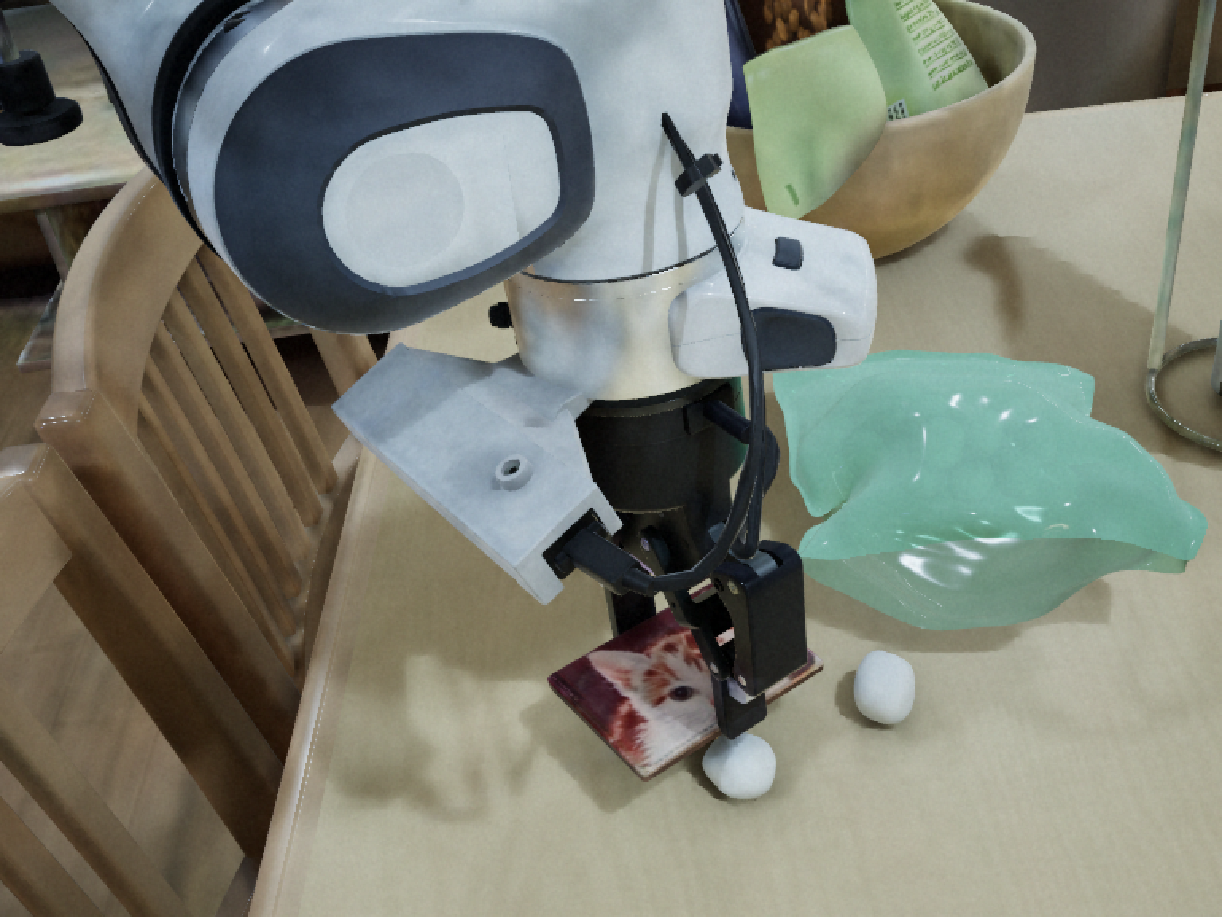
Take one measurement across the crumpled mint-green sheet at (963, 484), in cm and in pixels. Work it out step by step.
Real span ≈ 16.5 cm
Opposite edges: (806, 508), (1153, 457)
Span in the image = √((1153 - 806)² + (508 - 457)²) = 351 px
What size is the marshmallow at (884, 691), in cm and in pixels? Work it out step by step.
Real span ≈ 3.3 cm
Opposite edges: (884, 651), (884, 724)
Span in the image = 724 - 651 = 73 px
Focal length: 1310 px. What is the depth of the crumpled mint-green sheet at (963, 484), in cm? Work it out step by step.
Distance = focal length × real span / span in the image = 1310 × 16.5 / 351 = 61.6 cm
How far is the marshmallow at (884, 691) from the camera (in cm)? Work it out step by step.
Distance = focal length × real span / span in the image = 1310 × 3.3 / 73 = 59.2 cm
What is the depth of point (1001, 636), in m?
0.63
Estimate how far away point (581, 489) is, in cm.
40.1
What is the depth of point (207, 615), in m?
0.79
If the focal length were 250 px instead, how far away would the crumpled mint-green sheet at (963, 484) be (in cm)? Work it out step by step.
Distance = focal length × real span / span in the image = 250 × 16.5 / 351 = 11.8 cm
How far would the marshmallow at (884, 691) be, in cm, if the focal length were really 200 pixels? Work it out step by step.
Distance = focal length × real span / span in the image = 200 × 3.3 / 73 = 9.0 cm
